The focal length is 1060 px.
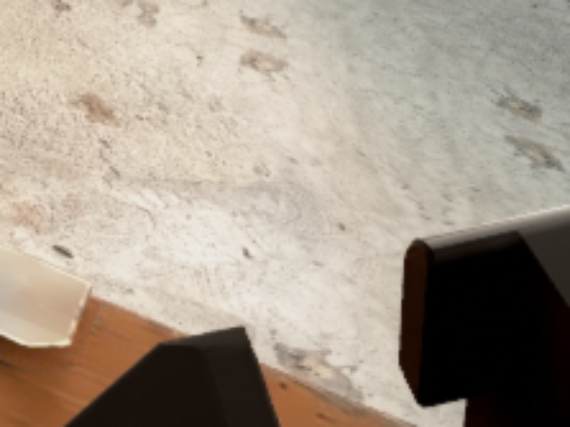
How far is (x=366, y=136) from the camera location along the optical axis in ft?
6.351

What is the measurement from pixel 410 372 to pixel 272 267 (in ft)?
4.632

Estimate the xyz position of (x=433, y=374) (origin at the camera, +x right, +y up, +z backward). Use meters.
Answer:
(0.013, -0.014, -0.094)

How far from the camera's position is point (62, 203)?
4.690 ft

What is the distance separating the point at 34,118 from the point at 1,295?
1429 mm

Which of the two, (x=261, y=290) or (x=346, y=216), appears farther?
(x=346, y=216)

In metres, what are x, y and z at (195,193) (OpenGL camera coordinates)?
(-0.134, 0.031, -1.580)

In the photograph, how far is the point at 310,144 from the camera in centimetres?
183.3

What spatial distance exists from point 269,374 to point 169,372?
0.409ft

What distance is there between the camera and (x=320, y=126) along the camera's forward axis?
1.899m

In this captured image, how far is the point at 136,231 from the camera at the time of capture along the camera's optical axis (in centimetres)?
144.6

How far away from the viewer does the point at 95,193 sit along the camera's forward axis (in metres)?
1.479

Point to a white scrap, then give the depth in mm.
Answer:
(11, 292), 184 mm

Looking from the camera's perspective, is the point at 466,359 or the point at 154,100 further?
the point at 154,100

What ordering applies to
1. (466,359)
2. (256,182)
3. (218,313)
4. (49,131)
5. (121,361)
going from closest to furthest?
(466,359) < (121,361) < (218,313) < (49,131) < (256,182)

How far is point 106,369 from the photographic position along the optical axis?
0.599 ft

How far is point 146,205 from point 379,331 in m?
0.370

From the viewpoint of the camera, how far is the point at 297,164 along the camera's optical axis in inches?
69.40
